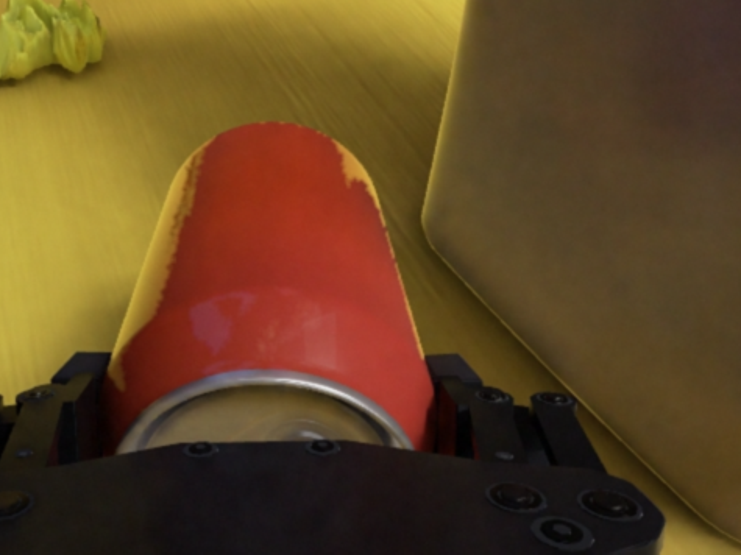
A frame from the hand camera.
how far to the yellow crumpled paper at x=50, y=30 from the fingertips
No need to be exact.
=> 30 centimetres
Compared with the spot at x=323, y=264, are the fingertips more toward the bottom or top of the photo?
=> bottom
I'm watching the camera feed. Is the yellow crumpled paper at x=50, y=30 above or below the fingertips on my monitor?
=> above
